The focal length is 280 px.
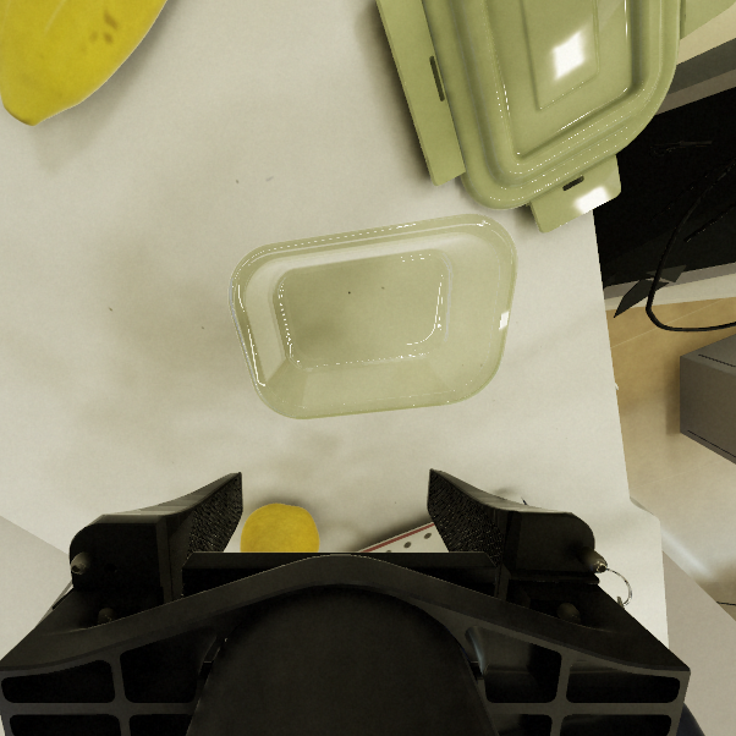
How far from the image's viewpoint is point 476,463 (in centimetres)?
26.5

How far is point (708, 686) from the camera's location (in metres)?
0.81

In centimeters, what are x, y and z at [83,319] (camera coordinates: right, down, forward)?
(-20.2, -3.1, 17.1)

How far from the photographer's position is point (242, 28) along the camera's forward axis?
0.452 ft

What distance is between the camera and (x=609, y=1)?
5.90 inches

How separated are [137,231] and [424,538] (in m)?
0.33

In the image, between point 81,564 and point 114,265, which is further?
point 114,265

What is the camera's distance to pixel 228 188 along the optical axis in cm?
15.9

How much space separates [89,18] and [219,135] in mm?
53

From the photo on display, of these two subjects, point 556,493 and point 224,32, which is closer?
point 224,32

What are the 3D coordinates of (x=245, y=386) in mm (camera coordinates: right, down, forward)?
(-101, 19, 206)

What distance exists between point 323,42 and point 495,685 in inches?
9.51

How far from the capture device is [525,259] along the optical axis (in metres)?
0.20

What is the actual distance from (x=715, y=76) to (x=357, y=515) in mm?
706

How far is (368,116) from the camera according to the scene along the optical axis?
0.16m

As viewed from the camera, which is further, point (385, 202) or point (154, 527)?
point (385, 202)

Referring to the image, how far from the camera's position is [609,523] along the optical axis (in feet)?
1.06
